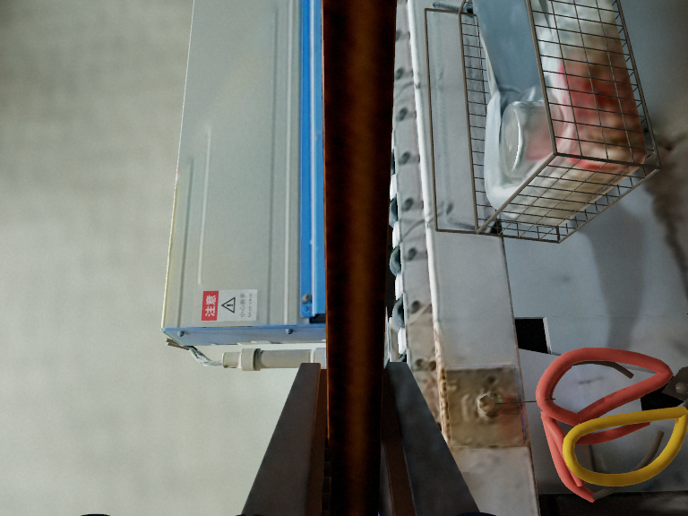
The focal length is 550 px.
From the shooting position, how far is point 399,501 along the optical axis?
0.251 feet

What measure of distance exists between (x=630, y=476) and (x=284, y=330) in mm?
344

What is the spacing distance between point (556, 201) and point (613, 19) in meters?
0.149

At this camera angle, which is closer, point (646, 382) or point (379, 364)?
point (379, 364)

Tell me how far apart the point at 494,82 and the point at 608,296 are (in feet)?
0.852

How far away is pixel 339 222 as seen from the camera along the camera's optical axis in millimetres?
75

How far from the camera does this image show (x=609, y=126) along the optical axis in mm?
395

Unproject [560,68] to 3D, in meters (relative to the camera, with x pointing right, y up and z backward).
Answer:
(0.165, 0.144, -0.417)

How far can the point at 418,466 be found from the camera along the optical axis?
0.273ft

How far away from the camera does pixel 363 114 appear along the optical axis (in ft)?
0.228

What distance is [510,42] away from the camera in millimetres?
475

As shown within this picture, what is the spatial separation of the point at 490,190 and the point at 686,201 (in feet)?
0.993

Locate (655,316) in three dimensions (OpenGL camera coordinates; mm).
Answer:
(329, -62, -579)

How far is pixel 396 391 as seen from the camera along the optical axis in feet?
0.354

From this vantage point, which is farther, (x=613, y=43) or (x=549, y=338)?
(x=549, y=338)

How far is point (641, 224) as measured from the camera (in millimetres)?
616

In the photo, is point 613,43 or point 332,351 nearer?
point 332,351

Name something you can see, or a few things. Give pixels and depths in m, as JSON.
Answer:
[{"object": "machine housing", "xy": [234, 336], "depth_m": 0.615}, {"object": "brown wood panel", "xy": [357, 429], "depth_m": 0.090}, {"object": "wire basket", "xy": [552, 132], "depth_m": 0.379}]
